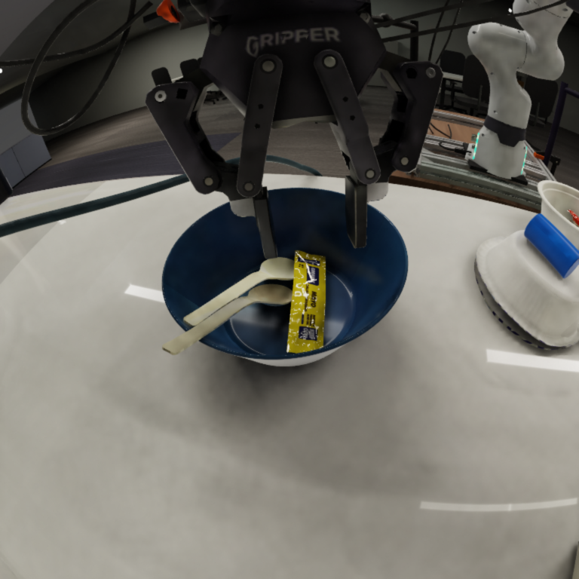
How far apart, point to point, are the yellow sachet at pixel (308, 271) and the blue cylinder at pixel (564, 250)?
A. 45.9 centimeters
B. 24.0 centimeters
B
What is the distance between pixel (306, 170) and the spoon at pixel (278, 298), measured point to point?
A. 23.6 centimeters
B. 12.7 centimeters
A
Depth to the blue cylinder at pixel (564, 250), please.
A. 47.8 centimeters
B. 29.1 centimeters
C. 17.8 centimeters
C
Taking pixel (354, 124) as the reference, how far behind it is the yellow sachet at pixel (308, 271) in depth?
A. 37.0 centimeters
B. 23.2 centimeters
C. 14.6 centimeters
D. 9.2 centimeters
C
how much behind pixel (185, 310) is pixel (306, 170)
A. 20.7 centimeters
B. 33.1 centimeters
A
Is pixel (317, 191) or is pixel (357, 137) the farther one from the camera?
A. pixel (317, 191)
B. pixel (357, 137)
A
